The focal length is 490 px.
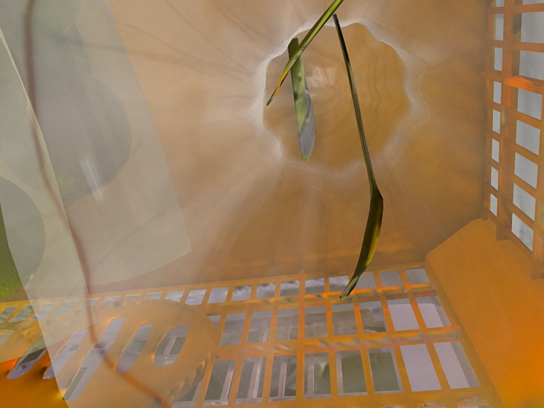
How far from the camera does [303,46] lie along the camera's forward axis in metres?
0.176

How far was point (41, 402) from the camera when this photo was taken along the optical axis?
8.40 inches

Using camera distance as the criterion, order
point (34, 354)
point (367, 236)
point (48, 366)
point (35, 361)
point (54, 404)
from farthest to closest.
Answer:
point (34, 354)
point (35, 361)
point (48, 366)
point (54, 404)
point (367, 236)

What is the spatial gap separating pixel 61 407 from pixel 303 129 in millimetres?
163

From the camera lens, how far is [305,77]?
0.776ft

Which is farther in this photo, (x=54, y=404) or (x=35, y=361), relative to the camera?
(x=35, y=361)

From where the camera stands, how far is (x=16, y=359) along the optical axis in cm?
24.7

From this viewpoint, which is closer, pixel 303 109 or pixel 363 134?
pixel 363 134

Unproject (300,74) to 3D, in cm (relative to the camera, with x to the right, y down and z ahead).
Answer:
(1.3, -6.0, 22.9)

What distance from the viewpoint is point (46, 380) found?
0.744 feet

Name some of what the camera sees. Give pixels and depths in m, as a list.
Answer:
- green leaf (325, 18): 0.156 m

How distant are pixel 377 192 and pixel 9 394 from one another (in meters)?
0.188

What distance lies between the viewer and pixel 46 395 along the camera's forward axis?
21.7cm

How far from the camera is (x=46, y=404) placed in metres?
0.212

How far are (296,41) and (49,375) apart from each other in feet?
0.730

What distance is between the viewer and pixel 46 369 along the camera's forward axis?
0.236 meters

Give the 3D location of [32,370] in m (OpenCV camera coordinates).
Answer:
(-0.117, 0.081, 0.236)
